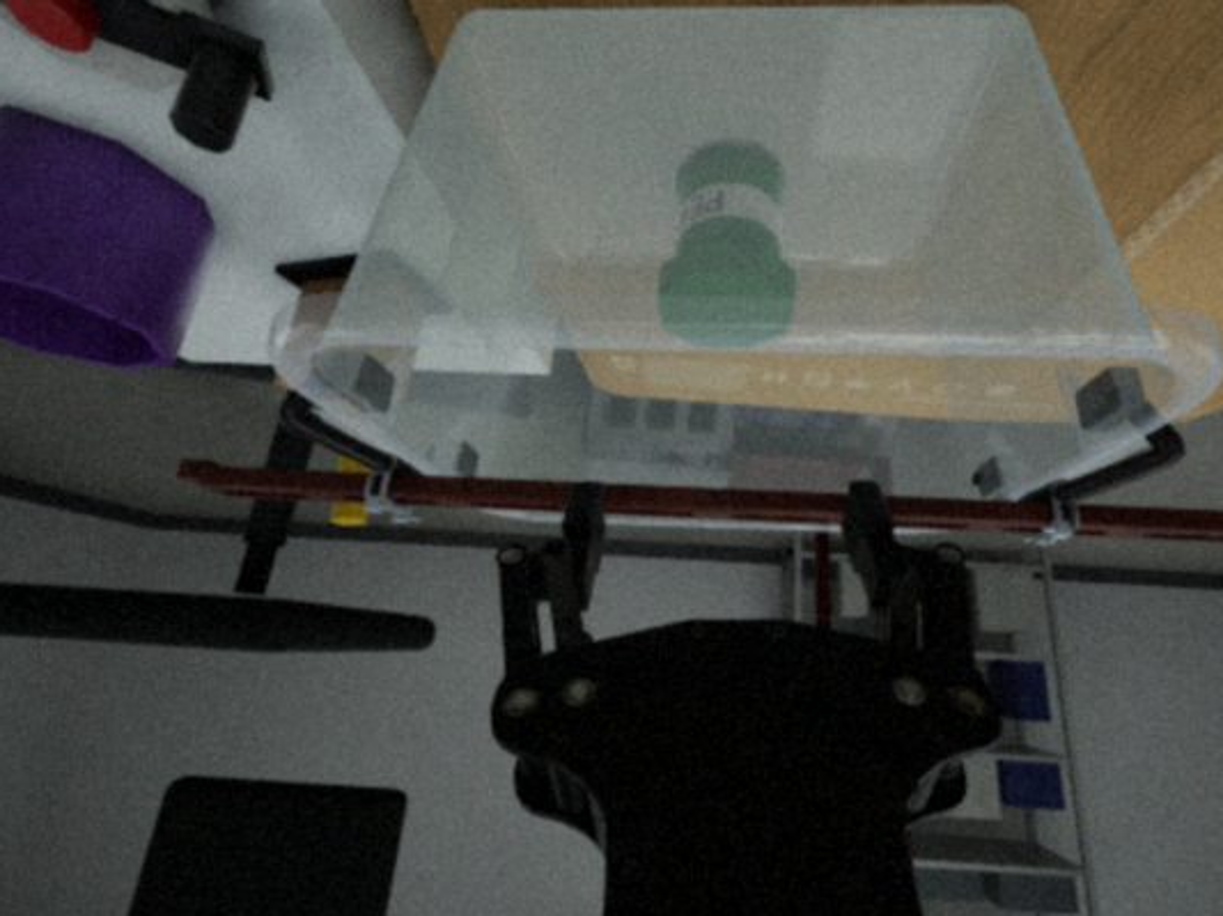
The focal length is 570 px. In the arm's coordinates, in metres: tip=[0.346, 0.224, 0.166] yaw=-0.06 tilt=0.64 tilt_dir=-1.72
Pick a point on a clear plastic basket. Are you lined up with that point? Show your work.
Clear plastic basket: pixel (524, 239)
Where the gripper would land, going straight down: (742, 49)
Offset right in the picture ≈ -0.060 m
Offset up in the picture ≈ 0.027 m, ignoring height (the point only appears below the landing spot because of the viewpoint)
Picture right, in the arm's axes = (cos(yaw), sin(yaw)) = (cos(-0.06), sin(-0.06)) = (0.998, -0.060)
Picture up, in the arm's axes = (-sin(yaw), cos(yaw)) = (0.060, 0.998)
Move = offset right × picture right + offset up × picture up = -0.060 × (0.998, -0.060) + 0.027 × (0.060, 0.998) = (-0.058, 0.031) m
Goal = tip + move = (0.346, 0.224) + (-0.058, 0.031) = (0.288, 0.255) m
Distance to move = √((-0.058)² + 0.031²) = 0.066 m
Lined up (within 0.02 m)? 0.066 ≥ 0.02, so no
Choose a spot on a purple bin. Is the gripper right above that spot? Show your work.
Purple bin: pixel (102, 295)
Where the gripper would land, going straight down: (742, 49)
Offset right in the picture ≈ -0.268 m
Offset up in the picture ≈ -0.049 m
Picture right, in the arm's axes = (cos(yaw), sin(yaw)) = (cos(-0.06), sin(-0.06)) = (0.998, -0.060)
Picture up, in the arm's axes = (-sin(yaw), cos(yaw)) = (0.060, 0.998)
Move = offset right × picture right + offset up × picture up = -0.268 × (0.998, -0.060) + (-0.049) × (0.060, 0.998) = (-0.270, -0.033) m
Goal = tip + move = (0.346, 0.224) + (-0.270, -0.033) = (0.076, 0.191) m
Distance to move = √((-0.270)² + (-0.033)²) = 0.272 m
Lined up (within 0.02 m)? 0.272 ≥ 0.02, so no
